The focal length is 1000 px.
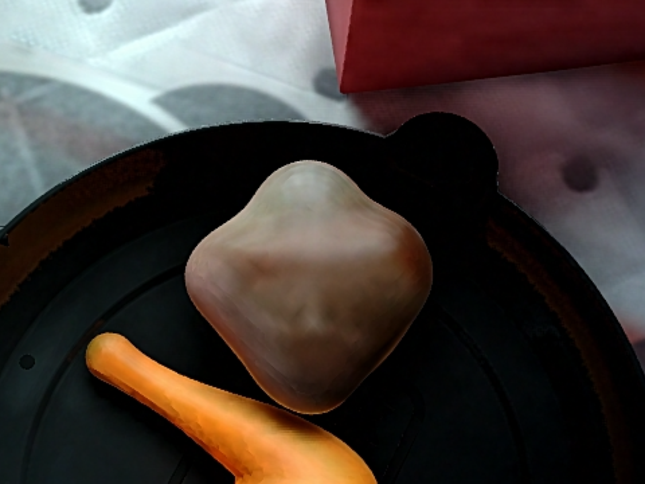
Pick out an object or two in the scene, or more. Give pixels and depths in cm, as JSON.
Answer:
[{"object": "orange chicken leg", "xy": [238, 428], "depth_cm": 20.3}]

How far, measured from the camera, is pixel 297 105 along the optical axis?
24.1 cm

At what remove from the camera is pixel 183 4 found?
0.25 meters

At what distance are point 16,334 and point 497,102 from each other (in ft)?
0.41

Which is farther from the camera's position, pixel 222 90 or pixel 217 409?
pixel 222 90

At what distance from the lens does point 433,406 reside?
219mm

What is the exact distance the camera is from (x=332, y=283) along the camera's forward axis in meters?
0.19

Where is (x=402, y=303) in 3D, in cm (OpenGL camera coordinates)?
(1.6, -1.2, -19.9)

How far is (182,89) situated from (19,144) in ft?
0.13

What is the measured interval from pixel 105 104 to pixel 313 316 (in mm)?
83

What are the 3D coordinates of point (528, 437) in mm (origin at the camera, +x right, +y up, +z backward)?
(44, -42, -216)

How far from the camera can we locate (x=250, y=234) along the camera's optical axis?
7.83 inches

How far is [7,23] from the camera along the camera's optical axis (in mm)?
243

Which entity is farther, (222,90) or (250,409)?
(222,90)

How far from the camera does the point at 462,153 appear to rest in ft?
0.72

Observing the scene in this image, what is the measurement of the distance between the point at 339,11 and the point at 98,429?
0.351 ft

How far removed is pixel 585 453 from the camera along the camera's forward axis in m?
0.21
